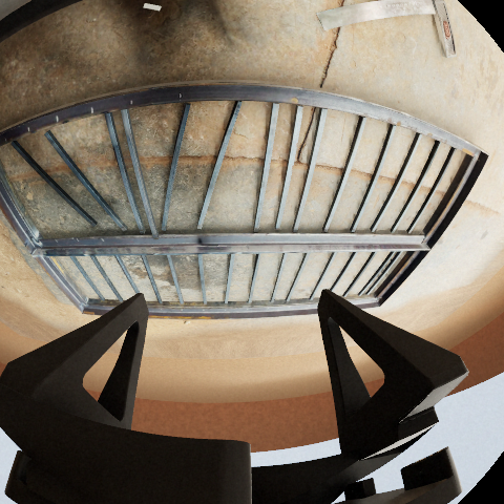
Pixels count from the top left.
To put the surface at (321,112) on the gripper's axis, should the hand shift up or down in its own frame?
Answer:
For pointing at the surface at (321,112), the required vertical shift in gripper coordinates is up.
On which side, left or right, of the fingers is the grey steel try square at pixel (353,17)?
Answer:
It's right for the grey steel try square at pixel (353,17).
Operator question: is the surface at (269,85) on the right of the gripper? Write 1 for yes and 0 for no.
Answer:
1
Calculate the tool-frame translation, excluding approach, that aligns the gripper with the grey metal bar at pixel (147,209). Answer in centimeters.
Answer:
The sideways and vertical offset from the gripper's axis to the grey metal bar at pixel (147,209) is 16.8 cm left and 8.5 cm down.
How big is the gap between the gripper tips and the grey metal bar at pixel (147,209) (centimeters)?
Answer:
I estimate 39.9 cm.
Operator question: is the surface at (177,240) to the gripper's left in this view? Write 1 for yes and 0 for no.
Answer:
1
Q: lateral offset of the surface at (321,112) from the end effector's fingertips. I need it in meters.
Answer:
I'd say 0.156 m right.
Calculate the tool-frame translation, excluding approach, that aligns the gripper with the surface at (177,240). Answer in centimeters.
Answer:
To line the gripper up with the surface at (177,240) in its own frame, it should move 11.8 cm left and 17.8 cm down.
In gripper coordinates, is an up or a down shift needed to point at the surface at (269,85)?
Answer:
For pointing at the surface at (269,85), the required vertical shift in the gripper's frame is up.
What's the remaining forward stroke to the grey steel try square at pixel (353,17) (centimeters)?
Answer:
27.5 cm or so.
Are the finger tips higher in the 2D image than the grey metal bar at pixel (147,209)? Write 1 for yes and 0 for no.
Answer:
0.
